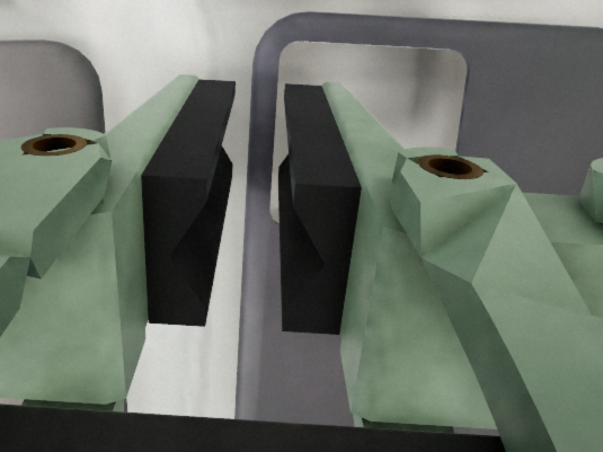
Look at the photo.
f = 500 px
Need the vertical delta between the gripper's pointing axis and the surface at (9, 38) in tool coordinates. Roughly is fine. up 2 centimeters
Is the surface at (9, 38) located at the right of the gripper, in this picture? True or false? false
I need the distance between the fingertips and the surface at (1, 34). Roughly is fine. 6 centimeters
